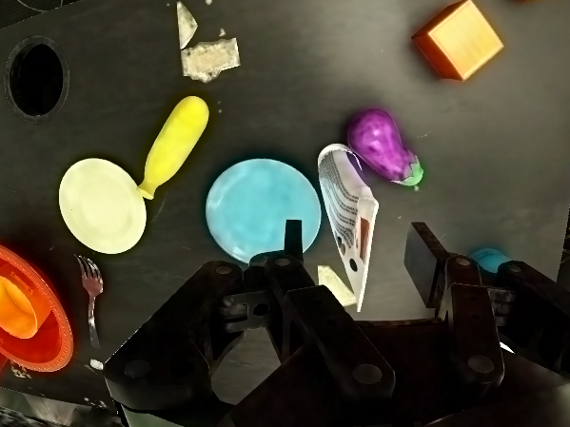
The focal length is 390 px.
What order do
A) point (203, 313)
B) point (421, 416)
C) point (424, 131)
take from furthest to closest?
1. point (424, 131)
2. point (203, 313)
3. point (421, 416)

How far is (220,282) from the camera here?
111 mm

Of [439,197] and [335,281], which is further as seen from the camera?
[335,281]

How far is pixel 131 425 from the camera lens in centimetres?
7.7

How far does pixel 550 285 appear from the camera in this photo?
10.4 cm

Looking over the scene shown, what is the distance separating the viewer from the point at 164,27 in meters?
0.285

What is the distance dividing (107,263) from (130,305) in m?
0.054

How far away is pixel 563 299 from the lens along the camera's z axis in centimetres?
9.6

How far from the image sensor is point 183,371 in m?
0.081

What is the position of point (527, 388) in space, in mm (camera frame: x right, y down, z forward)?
(54, 41, 70)

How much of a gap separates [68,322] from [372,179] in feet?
1.092

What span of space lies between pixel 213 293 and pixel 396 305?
1.012ft

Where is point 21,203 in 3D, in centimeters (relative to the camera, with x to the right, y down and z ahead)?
(-28.5, -0.5, 35.0)

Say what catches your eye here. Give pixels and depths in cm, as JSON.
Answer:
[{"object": "yellow banana", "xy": [161, 161], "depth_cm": 29.7}, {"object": "toothpaste tube", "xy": [348, 205], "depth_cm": 19.1}, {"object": "purple toy eggplant", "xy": [373, 147], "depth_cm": 28.0}, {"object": "fork", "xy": [94, 284], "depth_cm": 37.9}]

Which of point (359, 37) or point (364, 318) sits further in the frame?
point (364, 318)

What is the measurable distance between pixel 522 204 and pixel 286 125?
9.60 inches

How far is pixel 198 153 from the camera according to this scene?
0.324 m

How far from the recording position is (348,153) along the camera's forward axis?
0.280 m
